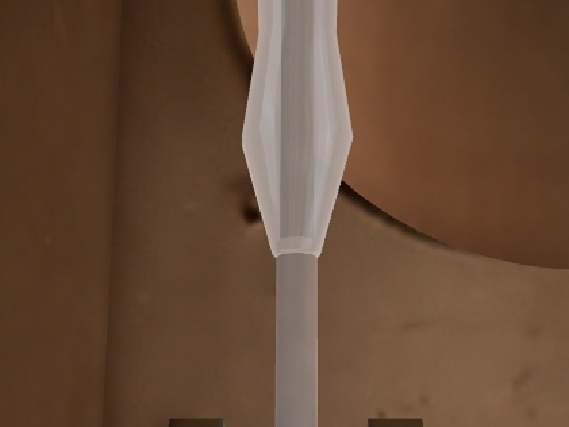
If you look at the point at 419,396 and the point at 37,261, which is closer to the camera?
the point at 37,261

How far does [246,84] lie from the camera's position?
16.2 cm

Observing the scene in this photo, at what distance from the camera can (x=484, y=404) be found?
14.8 centimetres

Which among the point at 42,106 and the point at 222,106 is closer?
the point at 42,106

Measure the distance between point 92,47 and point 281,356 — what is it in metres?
0.052

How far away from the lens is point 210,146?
0.524 feet

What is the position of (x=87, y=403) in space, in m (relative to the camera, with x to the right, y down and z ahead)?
(-0.026, 0.025, 0.140)

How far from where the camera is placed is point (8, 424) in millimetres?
106

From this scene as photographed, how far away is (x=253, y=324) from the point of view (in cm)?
15.2

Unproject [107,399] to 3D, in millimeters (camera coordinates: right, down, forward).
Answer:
(-25, 26, 150)

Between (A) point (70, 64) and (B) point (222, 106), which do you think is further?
(B) point (222, 106)

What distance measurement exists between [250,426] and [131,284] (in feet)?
0.088

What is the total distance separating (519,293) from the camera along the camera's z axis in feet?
0.500

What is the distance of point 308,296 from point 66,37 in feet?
0.142

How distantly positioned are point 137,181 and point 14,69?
51mm

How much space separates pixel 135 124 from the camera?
161 millimetres

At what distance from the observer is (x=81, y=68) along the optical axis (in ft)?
0.453
